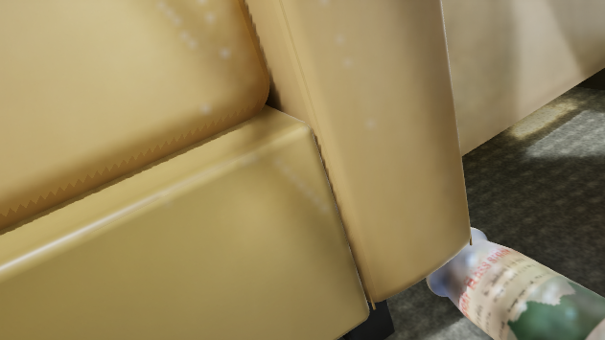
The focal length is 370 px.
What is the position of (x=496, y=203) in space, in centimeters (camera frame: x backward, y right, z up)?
(-52.5, 27.2, -4.7)

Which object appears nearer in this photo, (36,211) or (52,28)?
(52,28)

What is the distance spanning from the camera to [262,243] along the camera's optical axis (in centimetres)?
21.9

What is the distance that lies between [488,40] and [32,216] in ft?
1.635

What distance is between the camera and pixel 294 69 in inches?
7.96

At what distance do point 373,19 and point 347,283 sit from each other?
16.9 cm

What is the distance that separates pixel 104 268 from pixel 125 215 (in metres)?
0.029

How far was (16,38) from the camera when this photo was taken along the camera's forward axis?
0.564 feet

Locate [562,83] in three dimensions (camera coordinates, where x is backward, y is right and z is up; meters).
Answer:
(-0.567, 0.394, 0.131)

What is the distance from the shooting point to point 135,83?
0.198 meters

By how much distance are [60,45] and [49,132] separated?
0.143 ft

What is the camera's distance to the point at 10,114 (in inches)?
7.05

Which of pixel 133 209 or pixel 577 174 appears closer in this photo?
pixel 133 209

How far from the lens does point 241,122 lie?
242mm

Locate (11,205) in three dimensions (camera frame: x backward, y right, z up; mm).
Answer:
(-193, -151, -18)

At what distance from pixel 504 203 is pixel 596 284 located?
156 mm

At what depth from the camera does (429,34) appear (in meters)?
0.219

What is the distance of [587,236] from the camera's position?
1.429ft

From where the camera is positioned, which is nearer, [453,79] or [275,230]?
[275,230]

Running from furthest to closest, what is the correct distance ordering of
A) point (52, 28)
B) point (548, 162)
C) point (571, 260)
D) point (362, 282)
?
point (548, 162) → point (571, 260) → point (362, 282) → point (52, 28)

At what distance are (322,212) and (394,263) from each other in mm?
74

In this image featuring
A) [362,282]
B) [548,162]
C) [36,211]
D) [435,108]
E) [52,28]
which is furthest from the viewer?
[548,162]

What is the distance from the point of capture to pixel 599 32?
574 mm
